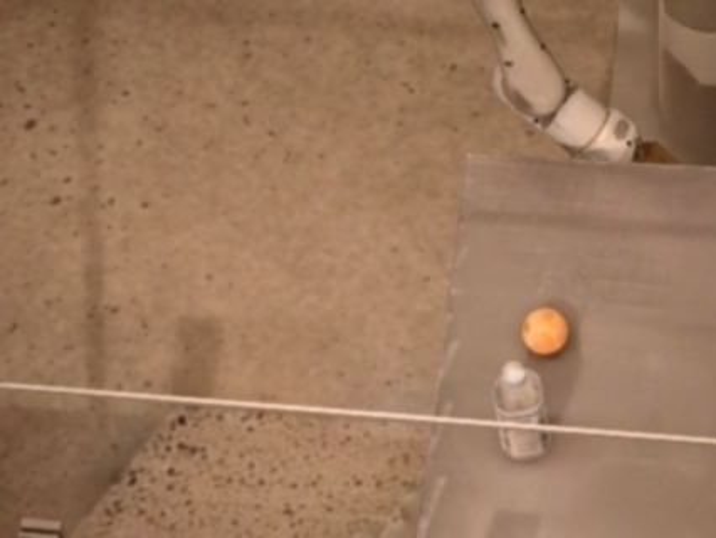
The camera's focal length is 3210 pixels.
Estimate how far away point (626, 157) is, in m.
4.302
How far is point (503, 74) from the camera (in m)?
4.251
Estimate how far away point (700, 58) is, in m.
4.575
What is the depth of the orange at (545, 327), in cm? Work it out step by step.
Physical size ≈ 5.9 cm
Opposite edges: (545, 308), (545, 354)
Apparent size = 354 - 308 = 46 px
Depth = focal length × physical size / apparent size = 3210 × 5.9 / 46 = 411.7 cm
